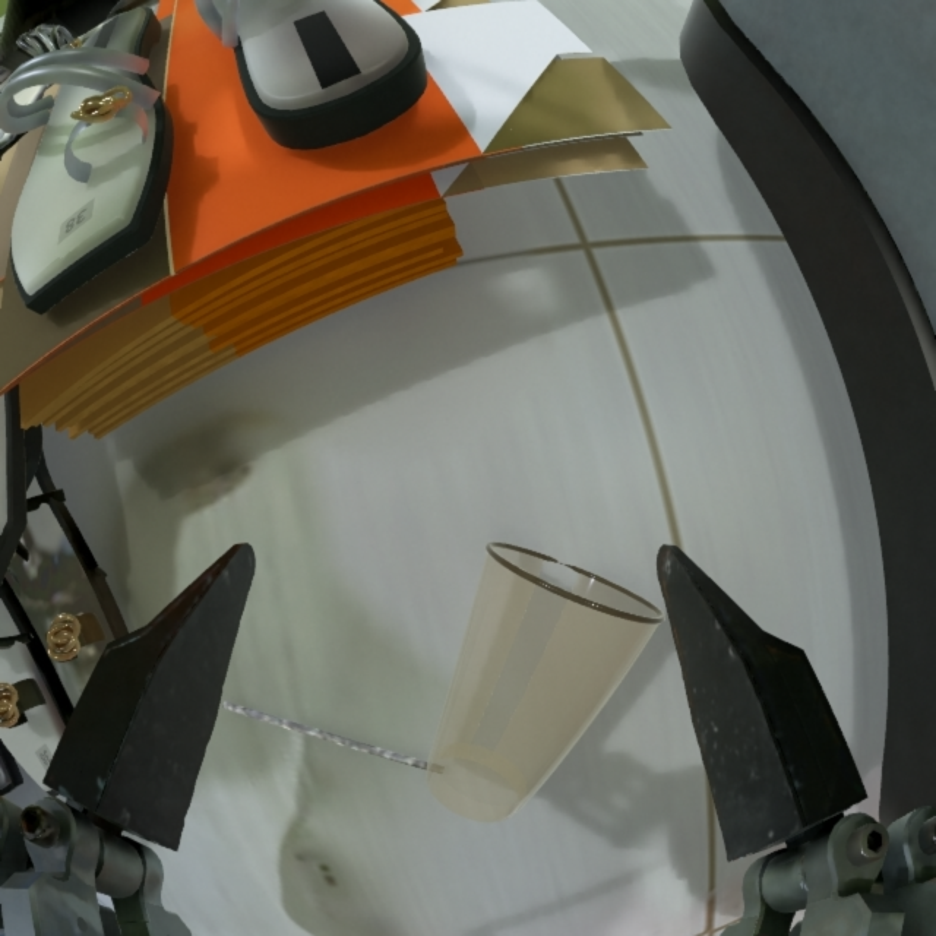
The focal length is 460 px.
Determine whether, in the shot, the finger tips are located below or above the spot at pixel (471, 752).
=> above
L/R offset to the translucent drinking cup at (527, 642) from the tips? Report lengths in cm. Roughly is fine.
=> right by 2 cm
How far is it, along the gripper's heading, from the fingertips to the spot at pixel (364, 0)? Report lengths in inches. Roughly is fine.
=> 5 in
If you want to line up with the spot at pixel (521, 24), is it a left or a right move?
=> right
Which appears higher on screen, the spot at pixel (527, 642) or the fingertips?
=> the fingertips
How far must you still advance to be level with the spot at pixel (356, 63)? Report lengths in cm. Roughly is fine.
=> 8 cm
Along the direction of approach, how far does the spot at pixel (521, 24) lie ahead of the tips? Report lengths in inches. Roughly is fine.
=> 6 in
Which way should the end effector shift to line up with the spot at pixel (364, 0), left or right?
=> left
